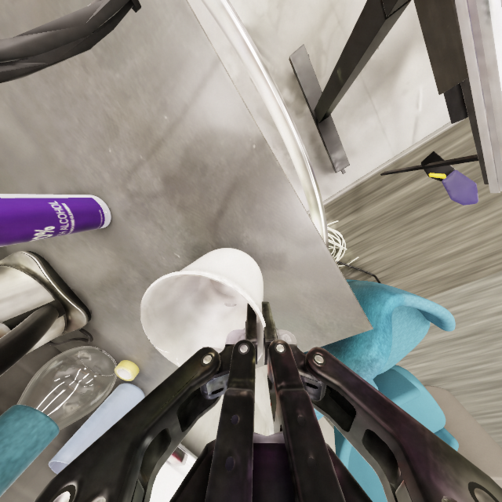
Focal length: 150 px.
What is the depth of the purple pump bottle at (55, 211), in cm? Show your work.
Actual size ≈ 4.8 cm
Endpoints: (55, 194), (55, 236)
Size in the image = 236 − 194 = 42 px
Distance = focal length × actual size ÷ size in the image = 150 × 4.8 ÷ 42 = 17.1 cm
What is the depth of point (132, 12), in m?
0.15
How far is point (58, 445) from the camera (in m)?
0.30
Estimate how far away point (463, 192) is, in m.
0.34
